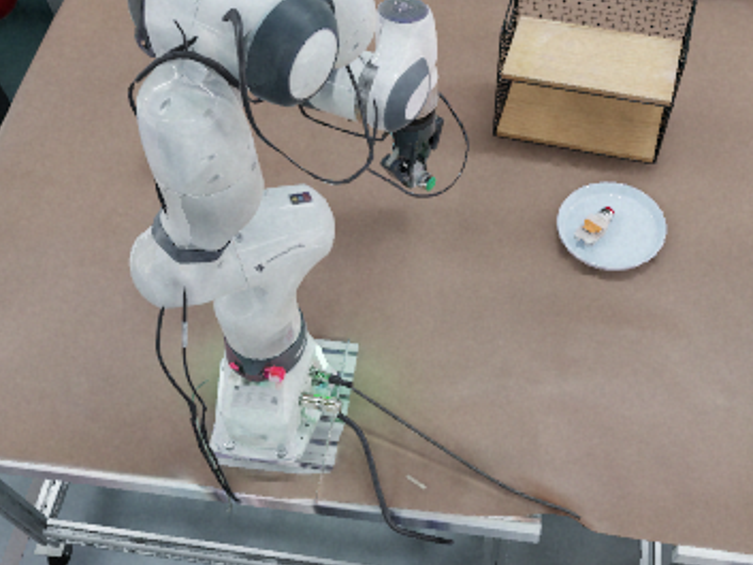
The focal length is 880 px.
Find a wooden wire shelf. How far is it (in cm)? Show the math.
Location: (602, 114)
Opposite edges: (499, 48), (680, 80)
Span in the image = sqrt((680 - 499)**2 + (80 - 48)**2) = 184 px
Physical span ~ 31.4 cm
Distance from the camera = focal length * physical span / span in the image = 880 * 31.4 / 184 = 150.2 cm
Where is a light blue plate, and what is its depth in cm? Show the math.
Location: (632, 224)
Opposite edges: (556, 227), (665, 227)
Span in the image = 665 - 556 = 109 px
Physical span ~ 18.6 cm
Distance from the camera = focal length * physical span / span in the image = 880 * 18.6 / 109 = 150.2 cm
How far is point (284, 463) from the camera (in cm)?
133.7
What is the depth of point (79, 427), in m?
1.38
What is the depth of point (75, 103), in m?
1.75
